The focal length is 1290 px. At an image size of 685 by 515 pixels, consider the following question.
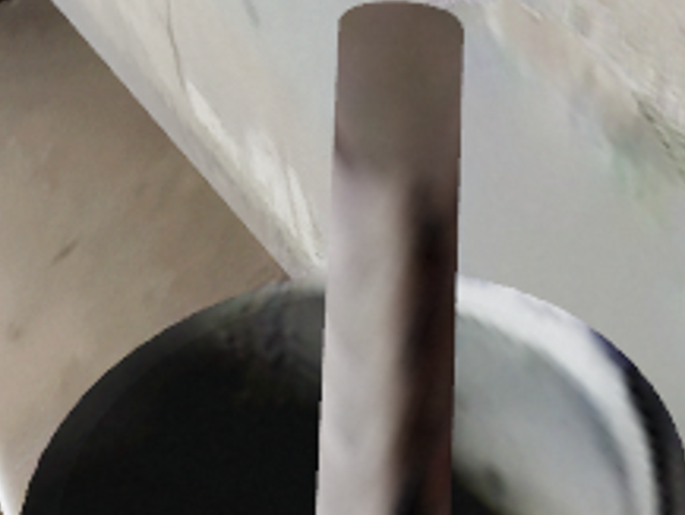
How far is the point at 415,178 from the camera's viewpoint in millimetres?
97

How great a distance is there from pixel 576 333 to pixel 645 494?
37 mm

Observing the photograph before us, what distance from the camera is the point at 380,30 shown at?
0.099 m

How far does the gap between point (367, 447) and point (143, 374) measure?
163 mm

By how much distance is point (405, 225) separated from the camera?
96 mm

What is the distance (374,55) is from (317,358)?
17.8cm

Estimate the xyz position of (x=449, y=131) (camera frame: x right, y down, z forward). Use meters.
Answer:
(0.008, -0.010, 0.099)

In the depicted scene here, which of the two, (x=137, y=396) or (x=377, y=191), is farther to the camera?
(x=137, y=396)

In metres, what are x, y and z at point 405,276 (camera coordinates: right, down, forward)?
(0.005, 0.001, 0.095)

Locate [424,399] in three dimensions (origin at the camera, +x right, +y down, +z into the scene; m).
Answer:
(0.006, 0.010, 0.094)

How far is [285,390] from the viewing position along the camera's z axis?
276mm

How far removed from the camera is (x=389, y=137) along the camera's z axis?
3.82 inches

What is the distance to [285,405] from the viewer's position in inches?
10.99

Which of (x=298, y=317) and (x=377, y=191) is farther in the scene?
(x=298, y=317)

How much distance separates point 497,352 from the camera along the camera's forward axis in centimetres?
26.0

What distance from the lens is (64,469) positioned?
0.766ft

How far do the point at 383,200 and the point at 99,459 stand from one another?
0.162 metres

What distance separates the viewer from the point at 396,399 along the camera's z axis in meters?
0.093

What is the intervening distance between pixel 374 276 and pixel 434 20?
2.1 centimetres
